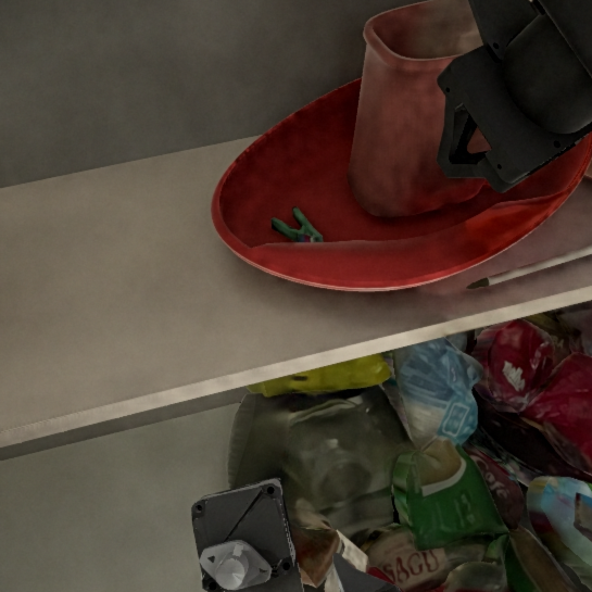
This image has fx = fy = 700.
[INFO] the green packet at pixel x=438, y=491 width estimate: 9.6cm.
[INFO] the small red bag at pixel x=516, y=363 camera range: 77.3cm.
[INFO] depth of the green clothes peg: 54.3cm.
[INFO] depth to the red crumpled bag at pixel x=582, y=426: 74.0cm.
